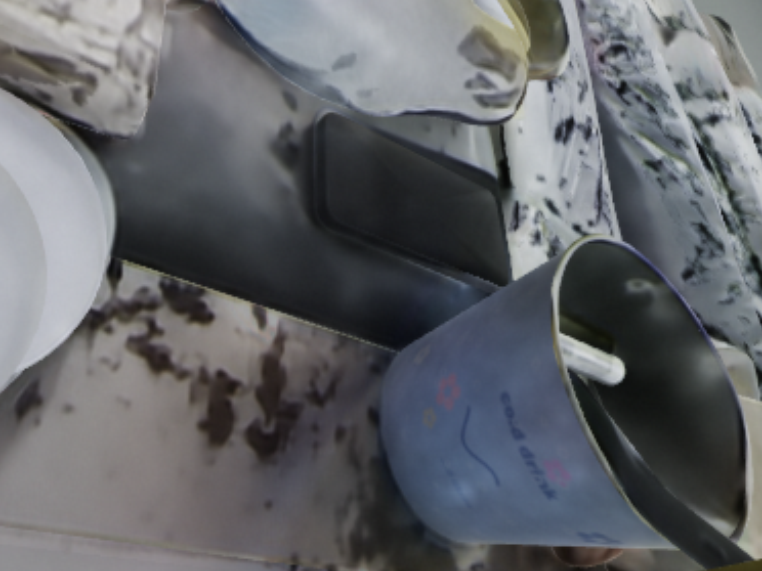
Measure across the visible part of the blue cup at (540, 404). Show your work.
True size ≈ 19.2 cm
Edge pixels: (383, 408), (739, 400)
Size in the image = √((739 - 383)² + (408 - 400)²) = 356 px
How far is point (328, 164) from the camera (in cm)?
43.5
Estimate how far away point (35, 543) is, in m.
0.28
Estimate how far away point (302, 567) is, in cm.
34.2
